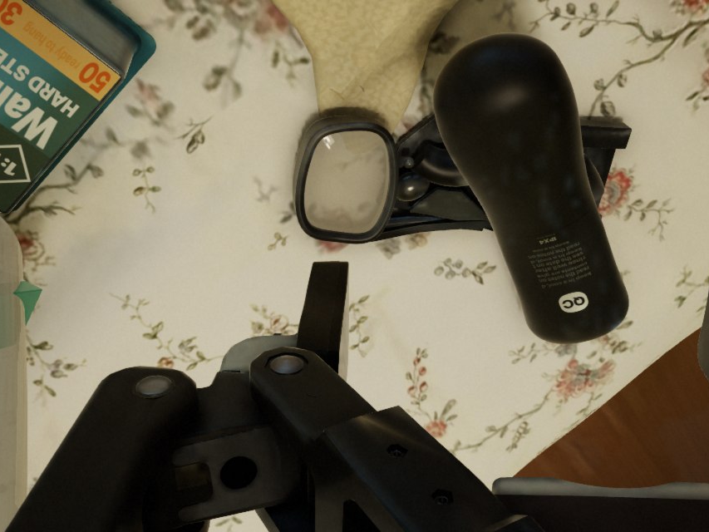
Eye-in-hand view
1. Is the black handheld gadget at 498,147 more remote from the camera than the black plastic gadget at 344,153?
no
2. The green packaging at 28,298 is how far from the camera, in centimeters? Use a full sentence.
The camera is separated from the green packaging at 28,298 by 32.3 centimetres.
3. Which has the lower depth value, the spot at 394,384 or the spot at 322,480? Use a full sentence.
Comparing how far the spot at 394,384 and the spot at 322,480 are from the camera, the nearer is the spot at 322,480.
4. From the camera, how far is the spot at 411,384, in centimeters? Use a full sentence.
The estimated depth of the spot at 411,384 from the camera is 42.9 centimetres.
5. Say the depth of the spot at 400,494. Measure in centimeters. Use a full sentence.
From the lens, the spot at 400,494 is about 8.8 centimetres away.
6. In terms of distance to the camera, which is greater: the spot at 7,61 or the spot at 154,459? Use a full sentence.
Between the spot at 7,61 and the spot at 154,459, the more distant from the lens is the spot at 7,61.
